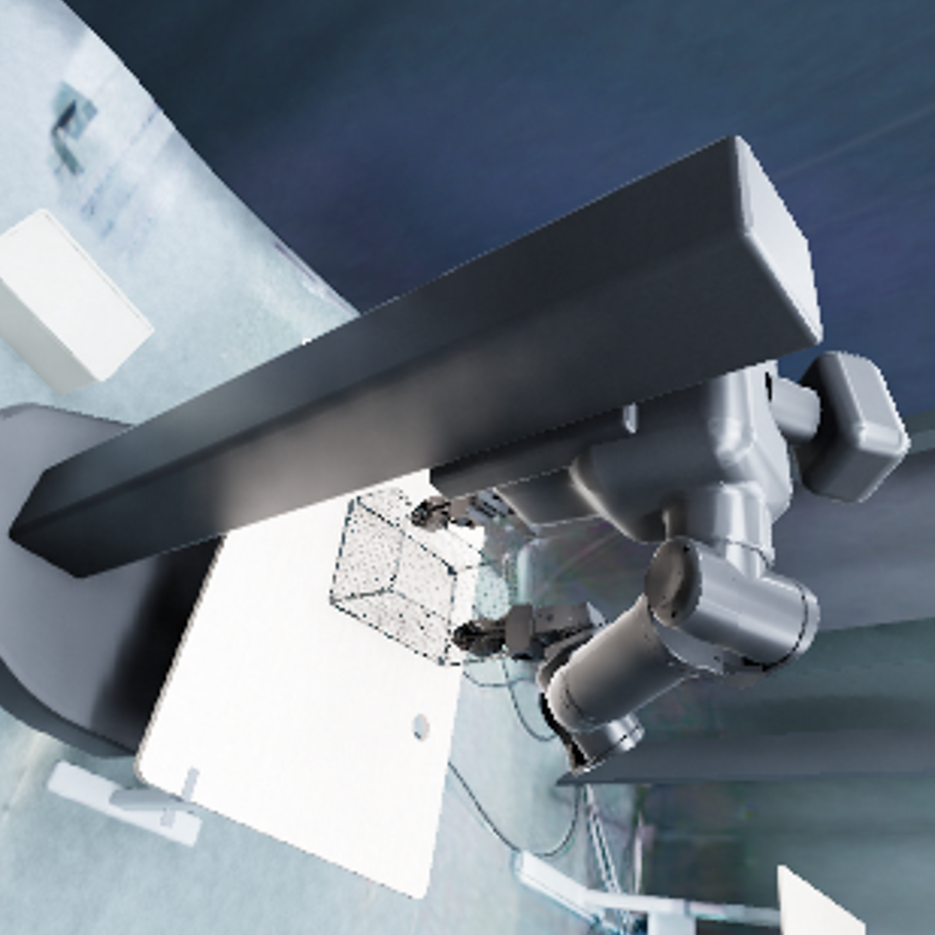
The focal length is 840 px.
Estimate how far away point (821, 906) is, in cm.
224.2
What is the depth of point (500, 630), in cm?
141.6
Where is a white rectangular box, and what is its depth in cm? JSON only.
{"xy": [49, 322], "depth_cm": 171.9}
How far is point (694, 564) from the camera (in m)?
0.77
